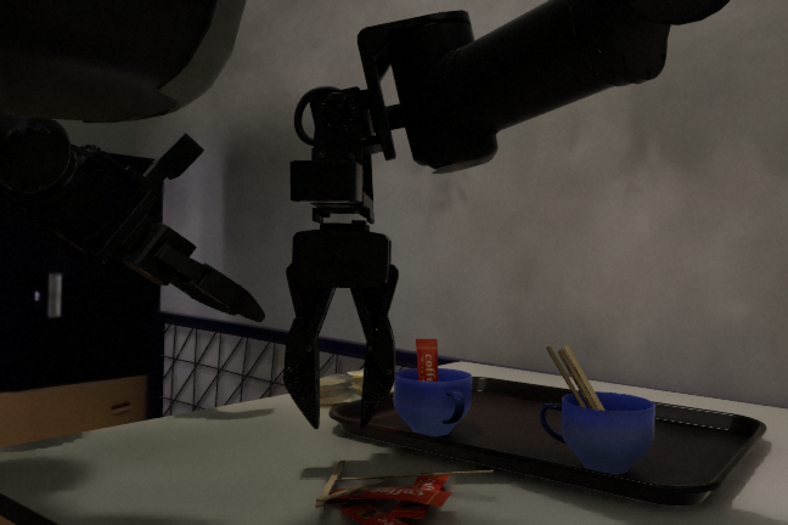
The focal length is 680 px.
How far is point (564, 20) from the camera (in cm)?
45.5
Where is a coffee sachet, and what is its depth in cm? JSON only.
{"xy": [427, 494], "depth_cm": 50.9}
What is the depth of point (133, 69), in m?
0.310
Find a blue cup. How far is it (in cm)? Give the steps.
Pixel: (428, 411)
Edge pixels: (394, 402), (471, 402)
Apparent size = 471 − 394 = 77 px
True size ≈ 8.2 cm
Distance from the camera = focal length × true size ÷ apparent size = 680 × 8.2 ÷ 77 = 72.4 cm
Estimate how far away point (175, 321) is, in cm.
186.0
